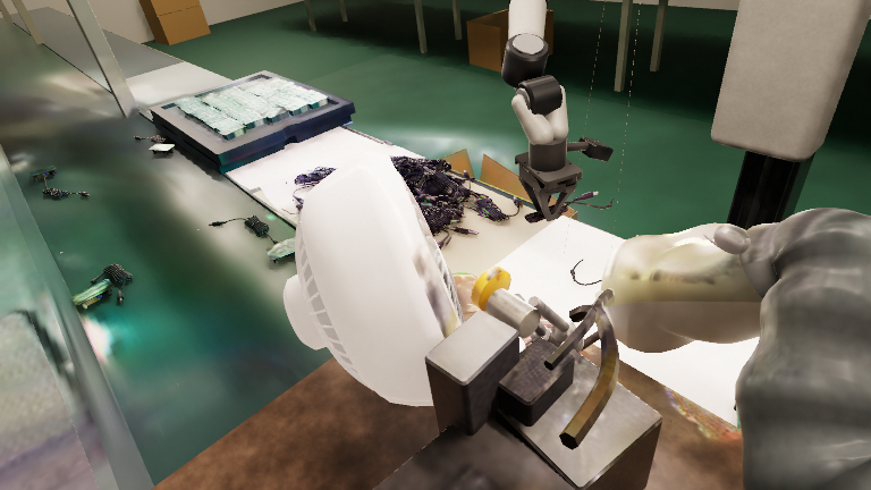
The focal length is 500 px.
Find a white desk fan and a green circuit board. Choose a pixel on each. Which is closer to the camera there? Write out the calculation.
White desk fan: at (358, 272), depth: about 40.7 cm
Green circuit board: at (282, 252), depth: about 94.9 cm
Comparison: 40.7 < 94.9
Closer to the camera: white desk fan
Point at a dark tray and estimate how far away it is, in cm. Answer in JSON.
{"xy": [280, 146], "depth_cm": 135.3}
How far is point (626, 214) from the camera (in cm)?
220.3
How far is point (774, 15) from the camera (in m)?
0.797
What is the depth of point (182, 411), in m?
0.700
